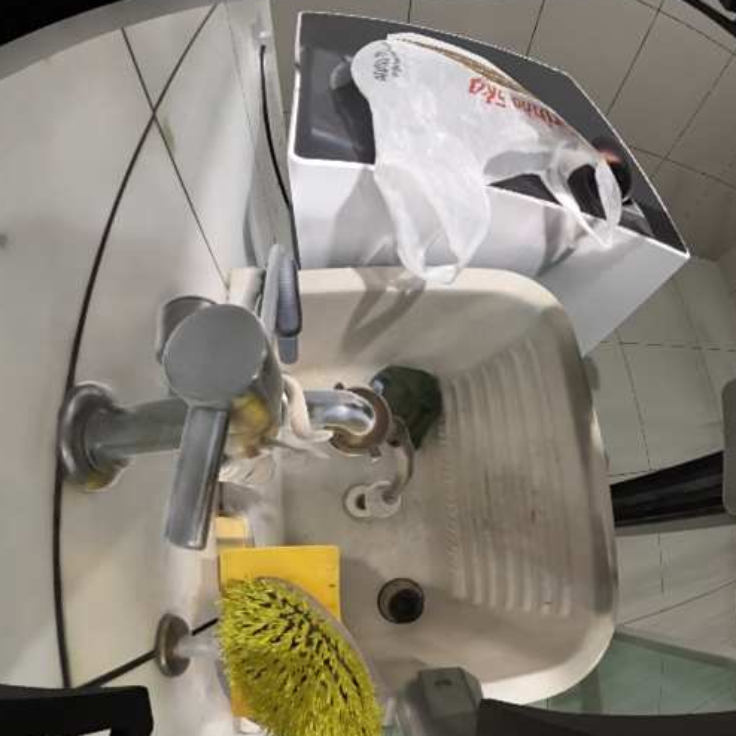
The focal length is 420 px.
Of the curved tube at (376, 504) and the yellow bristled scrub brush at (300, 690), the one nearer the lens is the yellow bristled scrub brush.
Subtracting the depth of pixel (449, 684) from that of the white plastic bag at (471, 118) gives 6.3 centimetres.
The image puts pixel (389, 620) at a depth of 52.1 centimetres.
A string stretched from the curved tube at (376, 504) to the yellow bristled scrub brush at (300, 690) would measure 15.0 centimetres.
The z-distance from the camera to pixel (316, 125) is 42.2 centimetres.
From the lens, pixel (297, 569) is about 22.1 centimetres away.
